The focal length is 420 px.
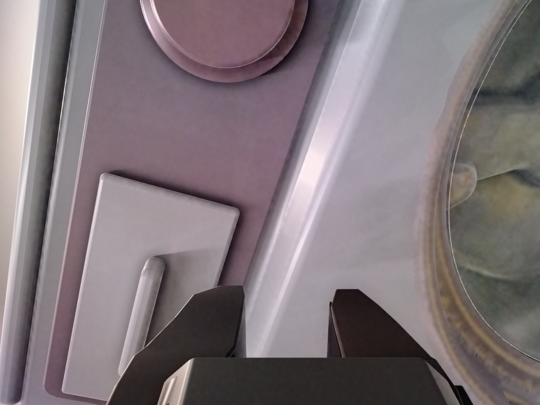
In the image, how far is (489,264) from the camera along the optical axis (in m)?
0.295

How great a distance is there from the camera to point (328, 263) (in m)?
0.147

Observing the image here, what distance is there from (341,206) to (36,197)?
10.7 centimetres

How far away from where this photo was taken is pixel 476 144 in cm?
24.5

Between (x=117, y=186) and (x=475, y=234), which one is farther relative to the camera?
(x=475, y=234)

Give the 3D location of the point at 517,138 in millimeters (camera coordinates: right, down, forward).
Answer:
(144, -37, 244)

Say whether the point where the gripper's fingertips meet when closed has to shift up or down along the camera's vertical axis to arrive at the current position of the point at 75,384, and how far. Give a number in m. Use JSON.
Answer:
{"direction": "down", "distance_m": 0.047}

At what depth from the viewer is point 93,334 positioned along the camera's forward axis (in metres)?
0.165

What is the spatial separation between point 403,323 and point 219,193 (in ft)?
0.277

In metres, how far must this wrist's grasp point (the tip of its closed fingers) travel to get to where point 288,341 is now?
0.052

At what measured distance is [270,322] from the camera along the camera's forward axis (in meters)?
0.157

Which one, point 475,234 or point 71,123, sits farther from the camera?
point 475,234

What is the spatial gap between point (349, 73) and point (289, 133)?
0.028m

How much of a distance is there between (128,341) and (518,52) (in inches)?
10.02

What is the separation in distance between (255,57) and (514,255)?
0.854 ft

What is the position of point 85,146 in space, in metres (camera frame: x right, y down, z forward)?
(-0.062, -0.019, 0.142)

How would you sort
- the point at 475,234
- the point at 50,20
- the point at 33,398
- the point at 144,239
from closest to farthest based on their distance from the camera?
1. the point at 50,20
2. the point at 144,239
3. the point at 33,398
4. the point at 475,234

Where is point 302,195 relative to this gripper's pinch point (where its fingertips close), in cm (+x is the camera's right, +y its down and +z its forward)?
(0.8, -3.1, 3.5)

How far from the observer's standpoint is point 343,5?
13.3 centimetres

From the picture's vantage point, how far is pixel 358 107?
0.128m

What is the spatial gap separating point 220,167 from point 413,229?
0.070 meters

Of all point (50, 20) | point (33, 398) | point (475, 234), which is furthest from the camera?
point (475, 234)

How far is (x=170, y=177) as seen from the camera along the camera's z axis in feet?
0.484

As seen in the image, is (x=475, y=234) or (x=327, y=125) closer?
(x=327, y=125)

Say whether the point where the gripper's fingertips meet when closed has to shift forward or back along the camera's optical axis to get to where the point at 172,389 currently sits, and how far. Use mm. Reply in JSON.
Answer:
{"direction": "back", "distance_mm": 73}

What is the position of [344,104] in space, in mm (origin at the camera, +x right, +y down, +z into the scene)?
(23, -31, 131)

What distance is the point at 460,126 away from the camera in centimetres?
24.0
